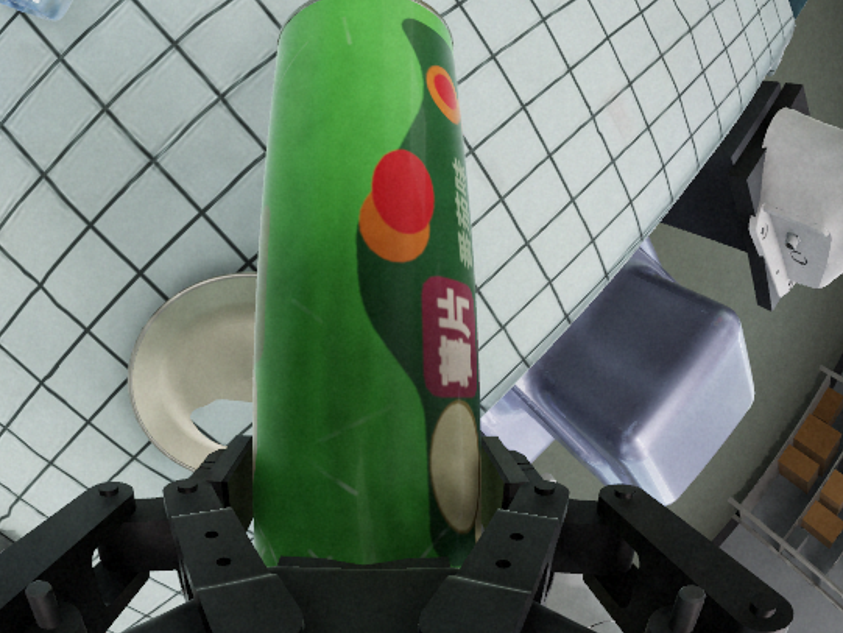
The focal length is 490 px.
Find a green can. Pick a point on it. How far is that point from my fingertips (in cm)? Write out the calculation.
Where the fingertips would meet: pixel (366, 467), depth ≈ 14.7 cm
Green can: pixel (348, 301), depth ≈ 11.5 cm
Forward = object depth − fingertip depth = 11.5 − 14.7 = -3.2 cm
Right of the fingertips ≈ -0.4 cm
Down from the fingertips ≈ -5.1 cm
Straight-line distance = √(forward² + right² + down²) = √((-3.2)² + (-0.4)² + (-5.1)²) = 6.0 cm
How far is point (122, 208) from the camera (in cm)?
22.6
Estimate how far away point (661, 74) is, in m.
0.299
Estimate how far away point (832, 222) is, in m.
0.296
